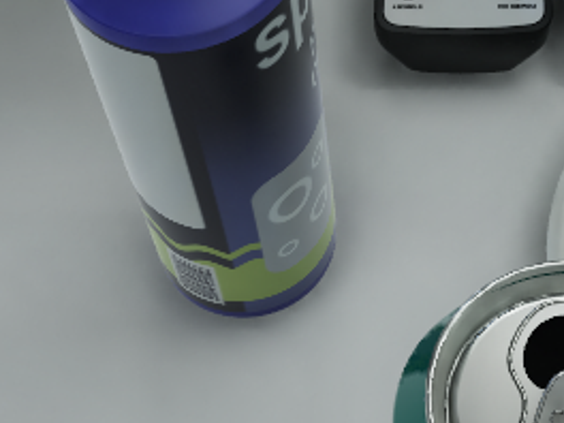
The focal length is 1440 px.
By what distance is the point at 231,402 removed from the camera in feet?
1.272

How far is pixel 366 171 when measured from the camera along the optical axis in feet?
1.368

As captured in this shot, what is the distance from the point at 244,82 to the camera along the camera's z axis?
11.68 inches

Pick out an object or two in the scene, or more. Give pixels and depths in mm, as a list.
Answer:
- blue bottle [248,204]: 340 mm

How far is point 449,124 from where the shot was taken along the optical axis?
1.384 feet

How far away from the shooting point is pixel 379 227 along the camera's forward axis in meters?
0.408

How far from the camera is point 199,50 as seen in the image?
0.925ft

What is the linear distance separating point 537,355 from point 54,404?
0.143 metres

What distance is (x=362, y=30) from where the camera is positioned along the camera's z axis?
0.439 m

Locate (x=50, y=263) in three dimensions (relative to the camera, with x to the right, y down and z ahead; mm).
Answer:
(-66, 15, 412)

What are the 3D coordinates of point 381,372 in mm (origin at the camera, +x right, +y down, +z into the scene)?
(27, 44, 388)

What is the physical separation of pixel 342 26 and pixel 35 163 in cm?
10.1

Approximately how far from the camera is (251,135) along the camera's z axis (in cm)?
31.5
